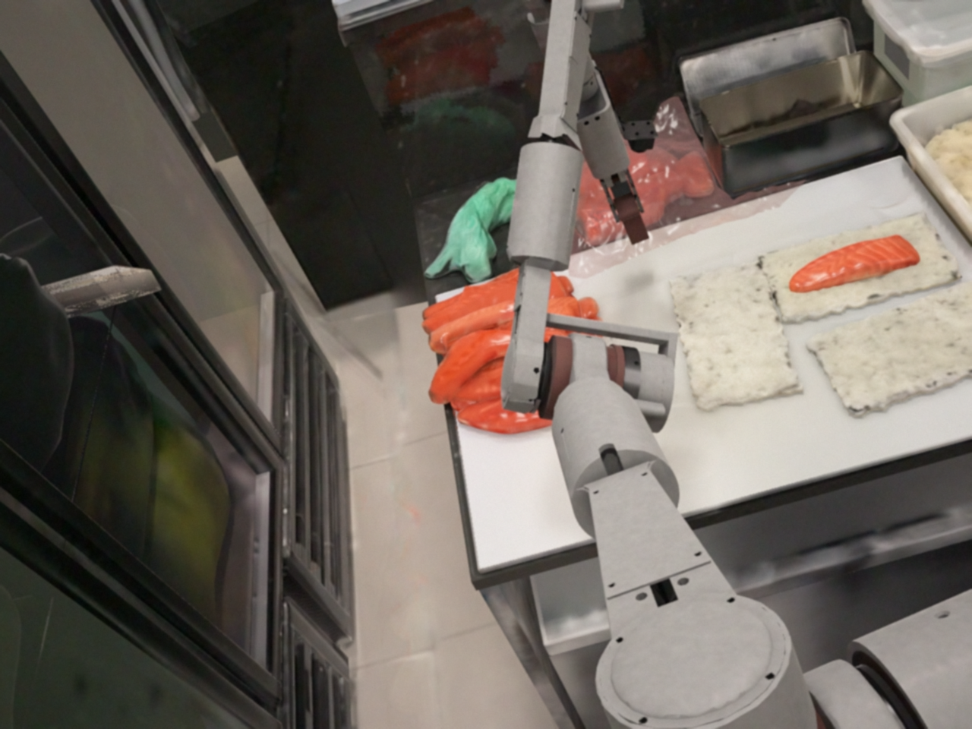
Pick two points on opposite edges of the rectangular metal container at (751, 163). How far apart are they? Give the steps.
Real size ≈ 13.3 cm
Edge pixels: (790, 72), (819, 172)
Size in pixels = √((819 - 790)² + (172 - 72)²) = 104 px
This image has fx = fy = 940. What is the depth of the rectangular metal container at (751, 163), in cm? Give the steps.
Depth = focal length × real size / size in pixels = 940 × 13.3 / 104 = 120.2 cm
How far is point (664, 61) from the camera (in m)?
1.245
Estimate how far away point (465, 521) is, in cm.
98.7
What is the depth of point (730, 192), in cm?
118.1
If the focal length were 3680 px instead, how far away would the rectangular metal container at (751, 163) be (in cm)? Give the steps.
Depth = focal length × real size / size in pixels = 3680 × 13.3 / 104 = 470.6 cm
